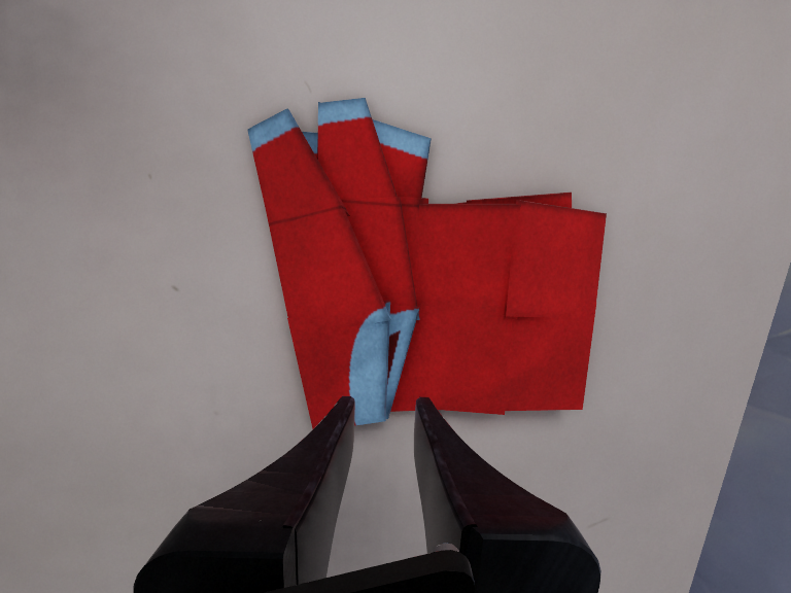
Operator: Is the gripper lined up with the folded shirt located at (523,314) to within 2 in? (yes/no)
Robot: No
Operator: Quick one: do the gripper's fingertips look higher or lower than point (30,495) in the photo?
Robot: Higher
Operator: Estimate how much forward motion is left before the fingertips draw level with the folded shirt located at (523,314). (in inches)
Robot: 3.1 in
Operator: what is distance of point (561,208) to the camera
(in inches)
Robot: 7.4 in
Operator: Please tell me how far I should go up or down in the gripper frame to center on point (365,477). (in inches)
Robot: Down 4.7 in
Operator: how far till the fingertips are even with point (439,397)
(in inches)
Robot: 3.2 in
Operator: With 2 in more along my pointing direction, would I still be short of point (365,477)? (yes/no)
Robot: Yes
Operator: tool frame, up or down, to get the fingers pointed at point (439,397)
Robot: Down
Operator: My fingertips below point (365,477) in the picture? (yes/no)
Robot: No
